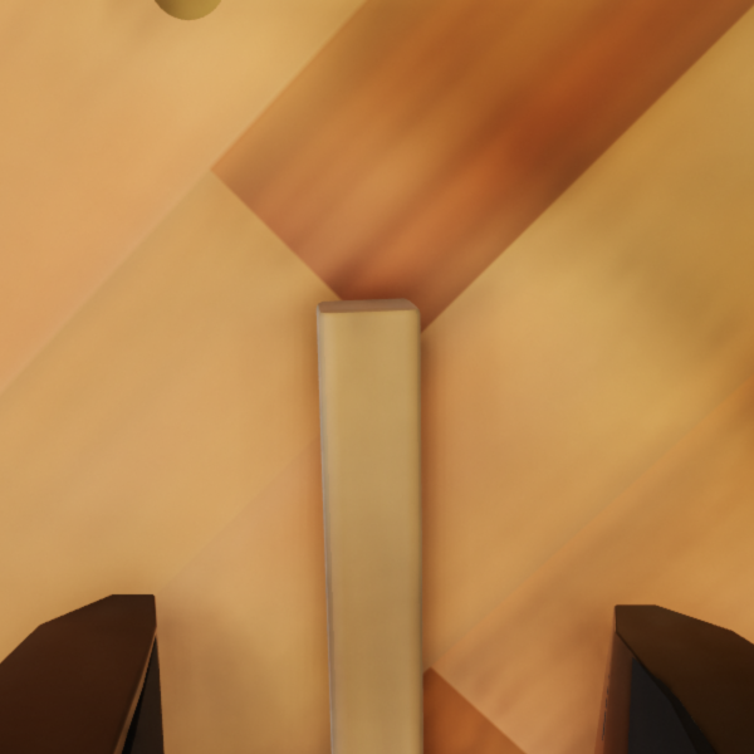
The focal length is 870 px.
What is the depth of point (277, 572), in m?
0.104
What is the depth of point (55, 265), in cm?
9.5
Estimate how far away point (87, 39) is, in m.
0.090
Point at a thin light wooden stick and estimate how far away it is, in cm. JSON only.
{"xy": [372, 483], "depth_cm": 9.1}
